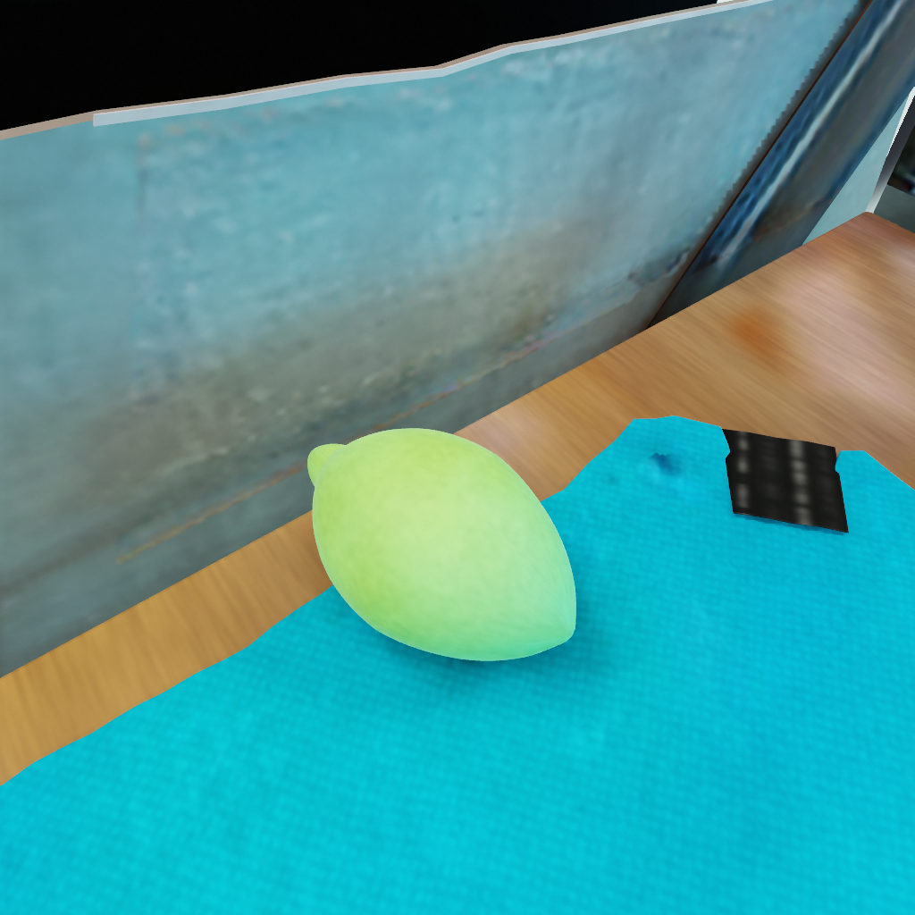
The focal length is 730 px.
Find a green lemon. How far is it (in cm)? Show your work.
Position in the image: (456, 540)
Edge pixels: (319, 556), (559, 534)
Apparent size = √((559 − 319)² + (556 − 534)²) = 241 px
Actual size ≈ 5.1 cm
Distance = focal length × actual size / apparent size = 730 × 5.1 / 241 = 15.4 cm
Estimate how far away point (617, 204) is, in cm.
25.6
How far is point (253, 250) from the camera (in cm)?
18.1
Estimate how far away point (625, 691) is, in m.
0.170
